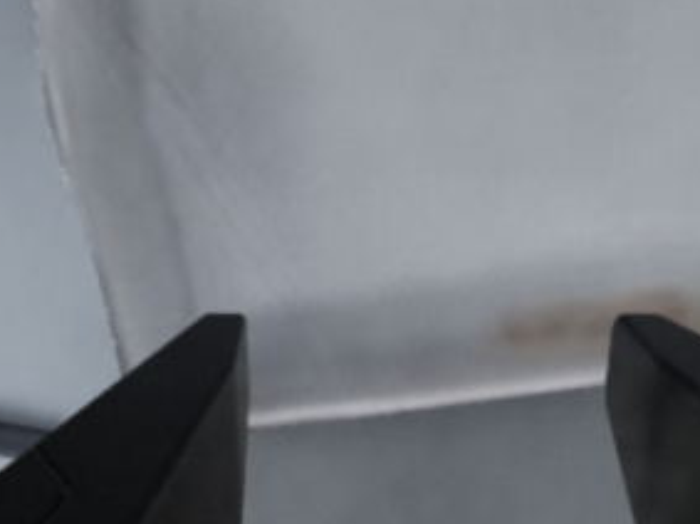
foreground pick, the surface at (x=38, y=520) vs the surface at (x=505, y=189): The surface at (x=38, y=520).
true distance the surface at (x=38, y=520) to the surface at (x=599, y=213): 16.5 centimetres.
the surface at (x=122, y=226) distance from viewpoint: 20.4 centimetres.
